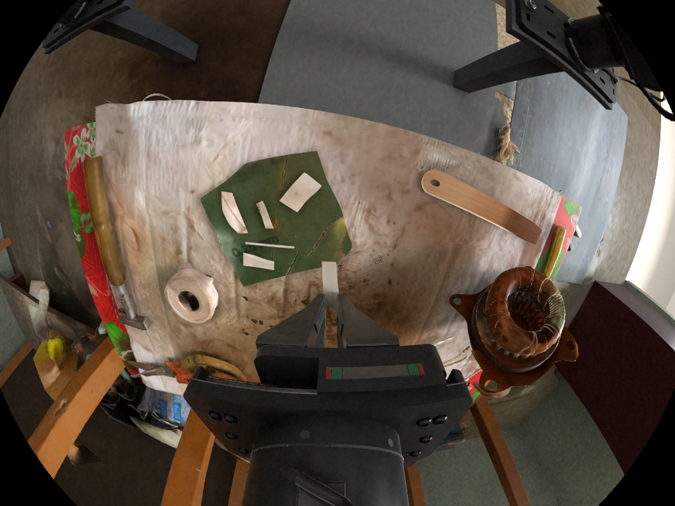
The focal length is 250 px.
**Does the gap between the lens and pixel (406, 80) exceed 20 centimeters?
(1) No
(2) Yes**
2

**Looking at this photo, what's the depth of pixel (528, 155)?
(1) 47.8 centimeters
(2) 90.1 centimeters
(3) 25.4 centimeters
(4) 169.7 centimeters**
1

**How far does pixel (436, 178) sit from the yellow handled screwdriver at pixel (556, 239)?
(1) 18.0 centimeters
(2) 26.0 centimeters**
1

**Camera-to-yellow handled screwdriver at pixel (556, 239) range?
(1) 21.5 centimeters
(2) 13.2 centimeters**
1

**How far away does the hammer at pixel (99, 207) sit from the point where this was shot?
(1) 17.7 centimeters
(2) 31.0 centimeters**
1

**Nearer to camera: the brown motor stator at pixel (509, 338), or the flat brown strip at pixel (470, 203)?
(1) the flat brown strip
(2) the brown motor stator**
2

